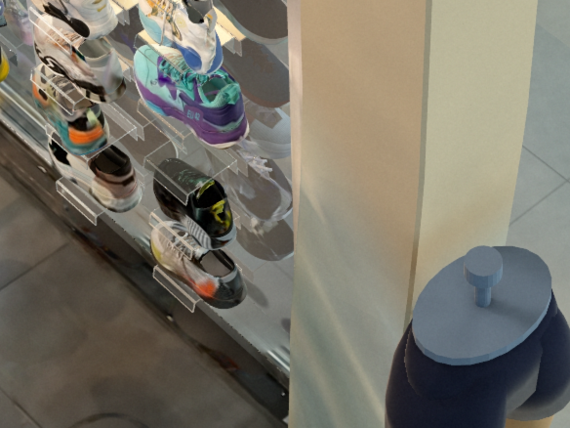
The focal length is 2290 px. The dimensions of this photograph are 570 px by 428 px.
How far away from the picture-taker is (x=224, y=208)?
4202 millimetres

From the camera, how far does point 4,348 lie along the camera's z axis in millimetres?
4609

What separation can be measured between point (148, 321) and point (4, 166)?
1.725 ft

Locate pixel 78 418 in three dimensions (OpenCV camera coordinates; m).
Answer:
(-0.406, 0.402, 4.500)

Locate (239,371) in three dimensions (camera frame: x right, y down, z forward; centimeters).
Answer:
(-9.0, 31.4, 456.1)

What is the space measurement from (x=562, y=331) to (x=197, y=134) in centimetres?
81.7

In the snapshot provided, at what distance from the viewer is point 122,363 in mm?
4579

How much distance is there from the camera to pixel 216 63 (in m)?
3.832

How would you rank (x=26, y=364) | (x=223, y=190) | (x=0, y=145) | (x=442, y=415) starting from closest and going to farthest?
1. (x=442, y=415)
2. (x=223, y=190)
3. (x=26, y=364)
4. (x=0, y=145)

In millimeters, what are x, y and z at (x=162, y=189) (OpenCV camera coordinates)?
(-229, -47, 4277)

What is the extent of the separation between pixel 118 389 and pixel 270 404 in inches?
12.01

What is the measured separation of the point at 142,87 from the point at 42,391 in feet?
2.656

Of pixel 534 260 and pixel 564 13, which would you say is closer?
pixel 534 260

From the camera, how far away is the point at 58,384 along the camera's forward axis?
4.552 meters

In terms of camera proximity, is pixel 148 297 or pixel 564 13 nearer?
pixel 148 297

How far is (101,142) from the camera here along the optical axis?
172.72 inches

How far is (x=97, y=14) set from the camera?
13.502 ft

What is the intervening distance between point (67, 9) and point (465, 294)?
42.37 inches

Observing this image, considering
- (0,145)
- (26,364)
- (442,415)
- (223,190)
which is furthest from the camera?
(0,145)

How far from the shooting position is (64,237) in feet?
15.691

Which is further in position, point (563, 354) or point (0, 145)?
point (0, 145)

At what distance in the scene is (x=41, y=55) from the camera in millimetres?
4321

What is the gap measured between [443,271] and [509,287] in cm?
10.4
